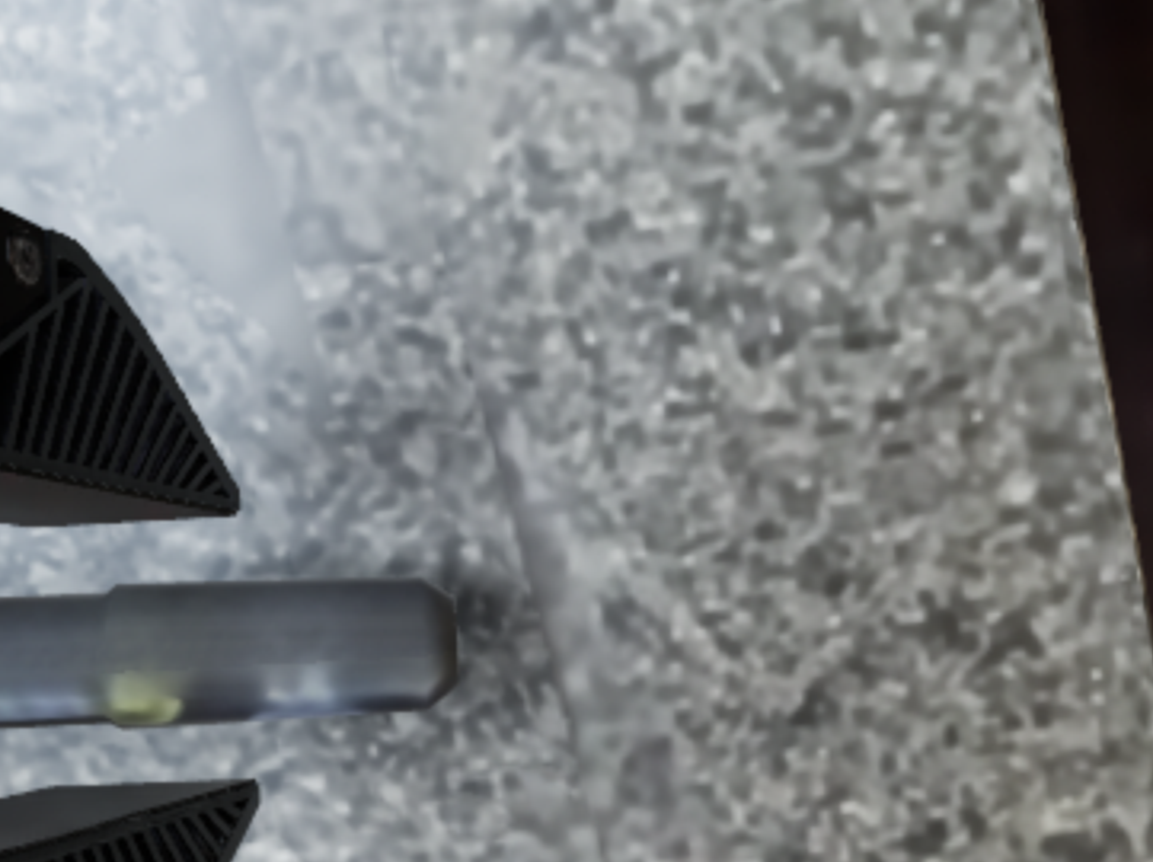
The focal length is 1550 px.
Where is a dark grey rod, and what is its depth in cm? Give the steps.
Pixel: (39, 636)
Edges: (103, 590), (112, 724)
Size in pixels = sqrt((112 - 103)**2 + (724 - 590)**2) = 134 px
True size ~ 1.7 cm
Distance = focal length * true size / size in pixels = 1550 * 1.7 / 134 = 19.7 cm
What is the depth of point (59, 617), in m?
0.192
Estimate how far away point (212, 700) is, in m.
0.194
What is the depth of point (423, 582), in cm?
20.3
